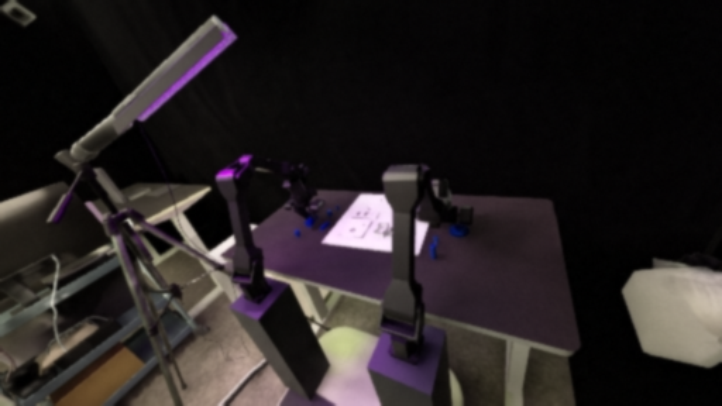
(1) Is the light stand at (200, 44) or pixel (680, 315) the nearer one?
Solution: The light stand at (200, 44), it seems.
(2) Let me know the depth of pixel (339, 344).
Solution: Maybe 1.131 meters.
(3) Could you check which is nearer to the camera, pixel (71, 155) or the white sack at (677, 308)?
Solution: The nearer one is pixel (71, 155).
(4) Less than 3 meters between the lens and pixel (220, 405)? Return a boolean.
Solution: True
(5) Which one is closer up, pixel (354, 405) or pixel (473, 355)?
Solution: Pretty sure it's pixel (354, 405).
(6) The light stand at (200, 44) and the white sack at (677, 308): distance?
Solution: It's about 1.764 meters.
